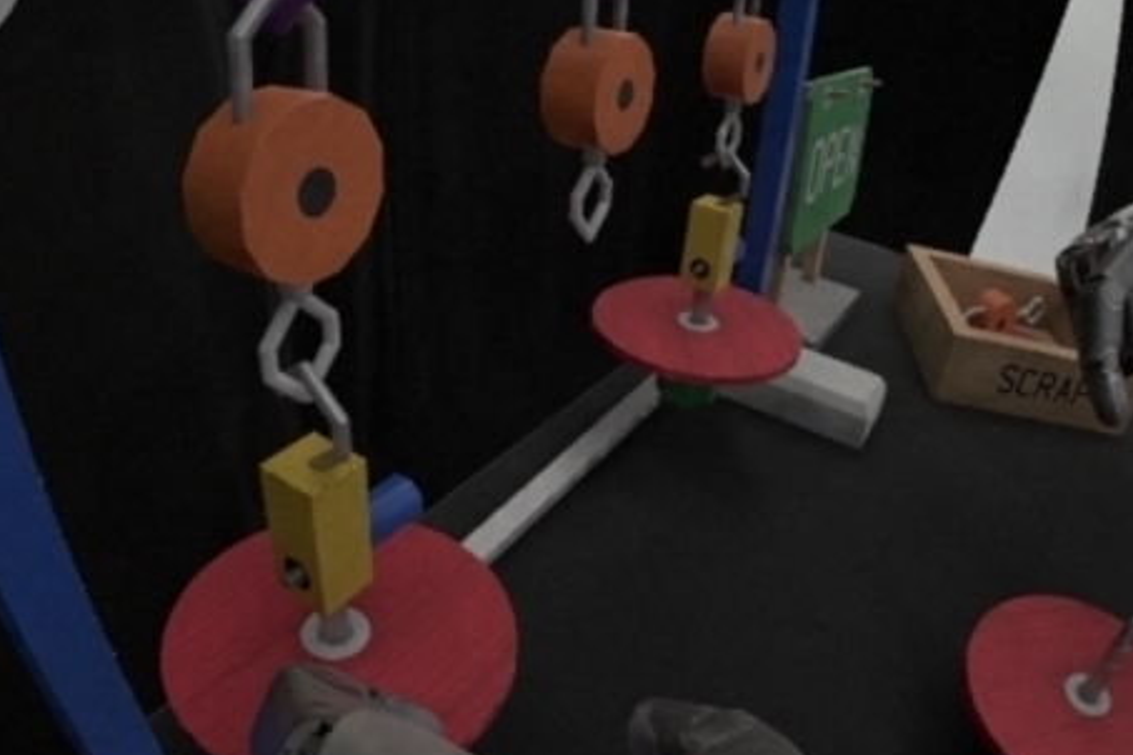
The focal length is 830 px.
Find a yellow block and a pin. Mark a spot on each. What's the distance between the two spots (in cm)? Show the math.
Yellow block: pixel (333, 481), depth ≈ 22.3 cm
Pin: pixel (383, 501), depth ≈ 26.2 cm
Difference across the image ≈ 1.0 cm
Depth difference = 26.2 - 22.3 = 3.9 cm
Straight-line distance = √(difference across the image² + depth difference²) = √(1.0² + 3.9²) = 4.0 cm
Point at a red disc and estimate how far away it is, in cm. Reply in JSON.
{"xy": [1086, 743], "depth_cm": 28.0}
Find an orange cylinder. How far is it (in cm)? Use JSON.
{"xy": [313, 203], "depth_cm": 17.7}
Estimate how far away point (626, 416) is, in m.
0.519
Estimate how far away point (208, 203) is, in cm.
16.5
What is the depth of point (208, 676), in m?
0.250
